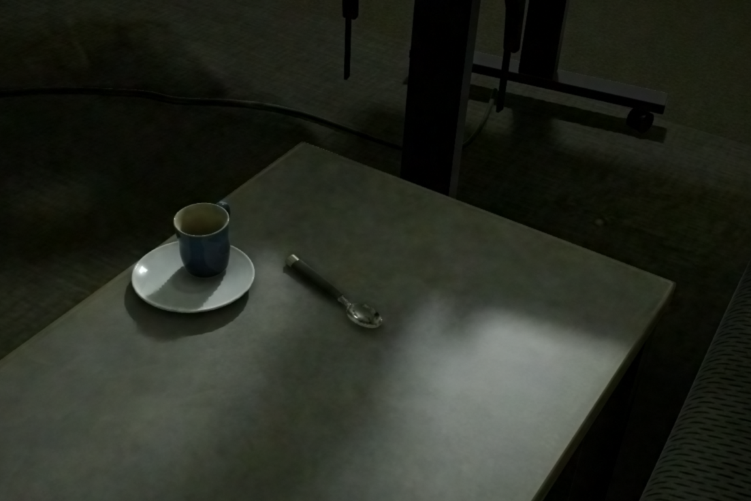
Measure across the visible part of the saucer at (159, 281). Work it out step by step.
True size ≈ 14.0 cm
Edge pixels: (132, 273), (252, 282)
Apparent size = √((252 - 132)² + (282 - 273)²) = 120 px
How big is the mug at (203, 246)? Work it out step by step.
True size ≈ 8.7 cm
Edge pixels: (200, 203), (206, 277)
Apparent size = √((206 - 200)² + (277 - 203)²) = 74 px
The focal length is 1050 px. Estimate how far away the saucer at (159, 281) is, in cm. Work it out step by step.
Depth = focal length × true size / apparent size = 1050 × 14.0 / 120 = 122.5 cm
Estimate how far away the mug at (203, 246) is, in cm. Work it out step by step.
Depth = focal length × true size / apparent size = 1050 × 8.7 / 74 = 123.4 cm
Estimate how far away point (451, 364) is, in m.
1.151
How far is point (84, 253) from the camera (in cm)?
197.9
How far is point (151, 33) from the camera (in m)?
2.700
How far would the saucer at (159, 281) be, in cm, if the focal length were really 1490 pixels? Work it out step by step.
Depth = focal length × true size / apparent size = 1490 × 14.0 / 120 = 173.8 cm
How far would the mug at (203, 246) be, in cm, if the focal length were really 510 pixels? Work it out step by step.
Depth = focal length × true size / apparent size = 510 × 8.7 / 74 = 60.0 cm
